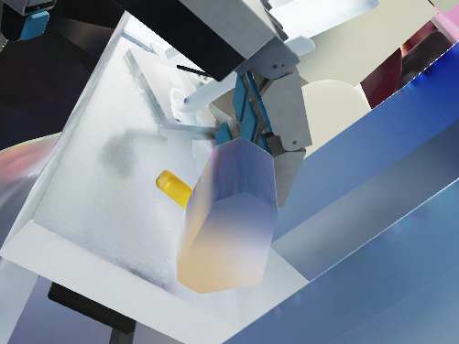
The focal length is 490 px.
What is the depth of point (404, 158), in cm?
34.7
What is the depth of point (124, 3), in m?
0.205
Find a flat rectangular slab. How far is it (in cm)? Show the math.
Position in the image: (172, 80)
Opposite edges: (166, 128), (181, 65)
Size in the image = sqrt((181 - 166)^2 + (128 - 65)^2) = 65 px
Actual size: about 6.0 cm
Depth = focal length * actual size / size in the image = 490 * 6.0 / 65 = 45.2 cm
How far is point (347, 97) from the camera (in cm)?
46.1
